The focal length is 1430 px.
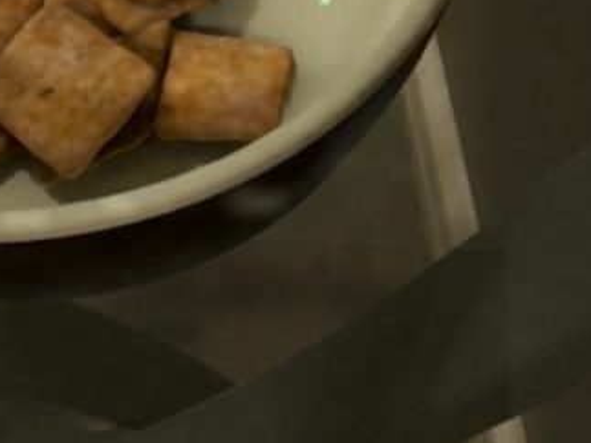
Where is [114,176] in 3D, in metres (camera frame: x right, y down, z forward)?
(-0.027, -0.007, 0.212)

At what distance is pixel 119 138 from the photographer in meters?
0.211

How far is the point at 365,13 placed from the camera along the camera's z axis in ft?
0.676

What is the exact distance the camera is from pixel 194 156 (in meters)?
0.212

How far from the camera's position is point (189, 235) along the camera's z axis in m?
0.160

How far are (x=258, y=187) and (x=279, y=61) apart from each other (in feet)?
0.198

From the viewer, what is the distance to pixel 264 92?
210 millimetres

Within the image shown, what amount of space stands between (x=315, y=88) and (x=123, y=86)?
2.8 cm

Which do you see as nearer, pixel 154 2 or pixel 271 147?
pixel 271 147

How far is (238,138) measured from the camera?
209 millimetres

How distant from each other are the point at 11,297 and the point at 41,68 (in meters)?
0.045

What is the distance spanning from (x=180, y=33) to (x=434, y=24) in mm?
64

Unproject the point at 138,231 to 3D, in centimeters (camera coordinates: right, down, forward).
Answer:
(-1.7, 0.1, 15.2)

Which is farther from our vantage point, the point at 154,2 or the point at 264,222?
the point at 154,2

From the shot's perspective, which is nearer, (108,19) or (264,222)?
(264,222)

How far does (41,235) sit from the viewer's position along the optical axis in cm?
14.8

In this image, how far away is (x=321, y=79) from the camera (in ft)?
0.686

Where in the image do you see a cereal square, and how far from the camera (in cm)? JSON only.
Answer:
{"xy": [251, 103], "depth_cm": 20.9}
